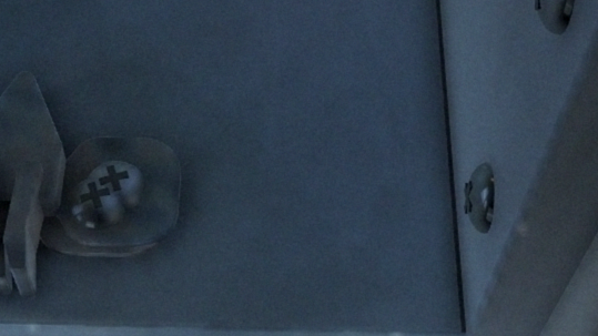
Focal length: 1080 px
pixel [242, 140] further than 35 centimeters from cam no
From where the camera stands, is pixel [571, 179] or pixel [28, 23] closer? pixel [571, 179]
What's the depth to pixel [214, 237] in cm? 14
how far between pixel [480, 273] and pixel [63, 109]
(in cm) 6
